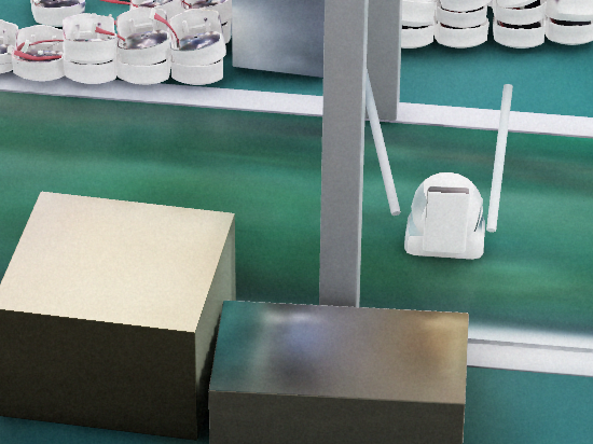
Q: distance between the big carton seen at x=114, y=336 and point x=4, y=268? ~1 ft
Q: distance between point x=8, y=345 and the small carton seen at x=316, y=356? ~1 ft
Q: distance between point x=366, y=164 and point x=139, y=374? ~2 ft
